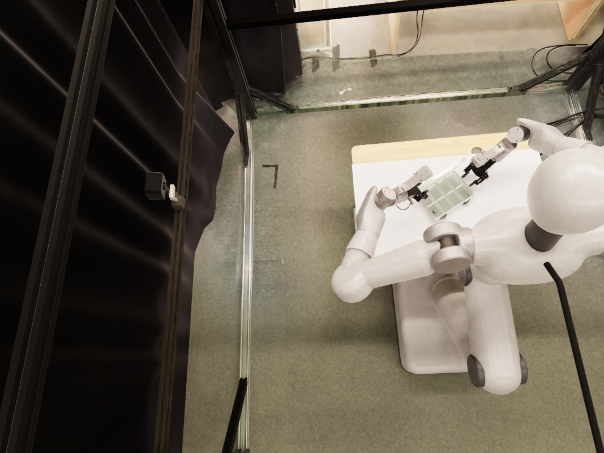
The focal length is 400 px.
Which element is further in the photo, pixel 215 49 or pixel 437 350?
pixel 215 49

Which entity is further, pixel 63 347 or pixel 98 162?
pixel 98 162

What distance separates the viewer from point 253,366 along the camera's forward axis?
2205 mm

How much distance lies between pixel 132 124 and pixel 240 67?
0.90 meters

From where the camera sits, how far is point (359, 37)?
282.6 cm

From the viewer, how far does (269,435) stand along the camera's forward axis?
2090 millimetres

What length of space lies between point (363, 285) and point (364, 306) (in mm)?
1143

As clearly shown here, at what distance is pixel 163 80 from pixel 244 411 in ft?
5.58

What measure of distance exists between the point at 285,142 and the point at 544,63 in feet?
5.85

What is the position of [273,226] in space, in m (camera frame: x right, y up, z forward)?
(-0.176, -0.002, 2.447)

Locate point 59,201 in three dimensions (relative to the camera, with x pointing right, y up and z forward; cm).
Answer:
(-45.9, 4.7, 76.4)

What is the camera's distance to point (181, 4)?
1.89 meters

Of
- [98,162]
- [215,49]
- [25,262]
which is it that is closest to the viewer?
[25,262]

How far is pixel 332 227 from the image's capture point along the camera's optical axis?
2.40 metres

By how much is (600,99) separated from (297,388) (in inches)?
100.61

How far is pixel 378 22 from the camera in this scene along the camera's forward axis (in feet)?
9.35

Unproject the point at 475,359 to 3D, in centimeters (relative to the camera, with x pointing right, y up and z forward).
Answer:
(59.8, -45.9, 136.4)

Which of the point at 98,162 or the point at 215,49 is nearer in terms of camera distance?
the point at 98,162

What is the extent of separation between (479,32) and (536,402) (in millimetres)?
2348

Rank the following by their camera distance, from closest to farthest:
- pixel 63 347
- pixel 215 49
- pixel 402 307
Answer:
pixel 63 347 < pixel 402 307 < pixel 215 49

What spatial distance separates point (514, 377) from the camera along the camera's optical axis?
4.290 feet

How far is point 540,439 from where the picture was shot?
1951 mm

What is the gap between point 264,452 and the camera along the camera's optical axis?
81.40 inches
